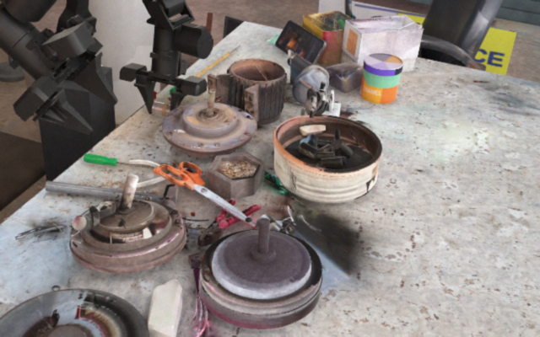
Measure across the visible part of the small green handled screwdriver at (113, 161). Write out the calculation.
Real size ≈ 13.9 cm
Edge pixels: (83, 157), (151, 168)
Size in pixels = sqrt((151 - 83)^2 + (168 - 157)^2) = 69 px
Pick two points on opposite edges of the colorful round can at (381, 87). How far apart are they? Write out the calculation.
Real size ≈ 8.7 cm
Edge pixels: (361, 85), (397, 89)
Size in pixels = sqrt((397 - 361)^2 + (89 - 85)^2) = 36 px
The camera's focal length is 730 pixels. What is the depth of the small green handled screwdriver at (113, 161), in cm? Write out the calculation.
Distance from the camera = focal length * real size / size in pixels = 730 * 13.9 / 69 = 147.1 cm
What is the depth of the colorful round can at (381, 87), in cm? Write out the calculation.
Distance from the camera = focal length * real size / size in pixels = 730 * 8.7 / 36 = 176.4 cm
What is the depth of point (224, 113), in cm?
152.2
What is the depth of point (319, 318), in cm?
114.5
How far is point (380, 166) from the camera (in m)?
1.53
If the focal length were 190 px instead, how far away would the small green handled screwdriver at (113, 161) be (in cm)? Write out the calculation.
Distance from the camera = focal length * real size / size in pixels = 190 * 13.9 / 69 = 38.3 cm
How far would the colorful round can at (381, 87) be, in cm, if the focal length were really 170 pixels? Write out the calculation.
Distance from the camera = focal length * real size / size in pixels = 170 * 8.7 / 36 = 41.1 cm
